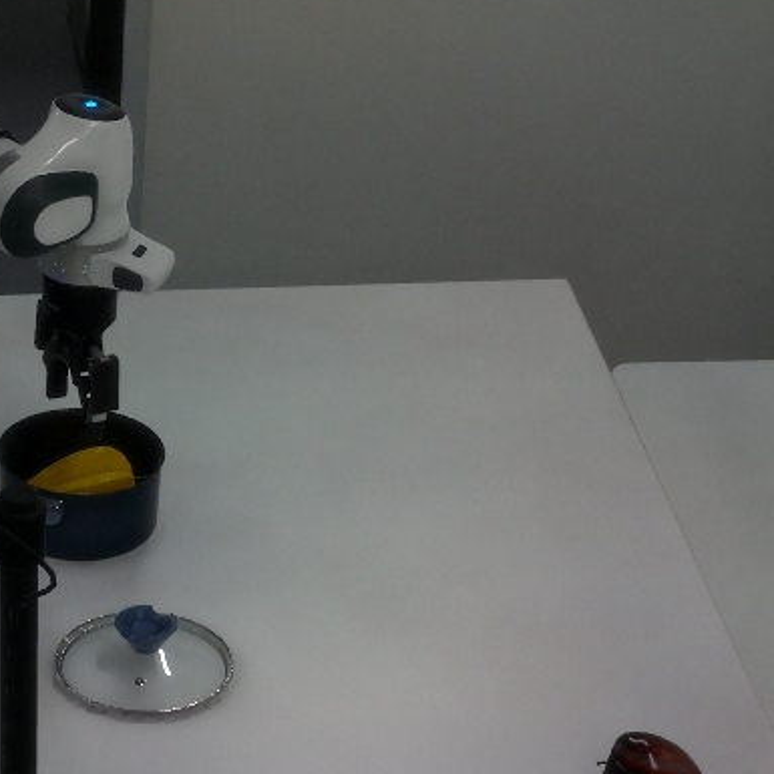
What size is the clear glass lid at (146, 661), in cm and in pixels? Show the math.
True span ≈ 17.3 cm
Opposite edges: (54, 661), (233, 661)
Apparent span = 233 - 54 = 179 px
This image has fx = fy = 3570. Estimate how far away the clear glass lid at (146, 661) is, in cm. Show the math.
Distance from the camera = focal length × true span / apparent span = 3570 × 17.3 / 179 = 345.0 cm
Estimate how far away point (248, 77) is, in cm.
454.4
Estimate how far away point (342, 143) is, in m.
4.602
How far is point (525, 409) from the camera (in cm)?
390.4
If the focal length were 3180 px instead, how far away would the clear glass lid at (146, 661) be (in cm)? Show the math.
Distance from the camera = focal length × true span / apparent span = 3180 × 17.3 / 179 = 307.3 cm
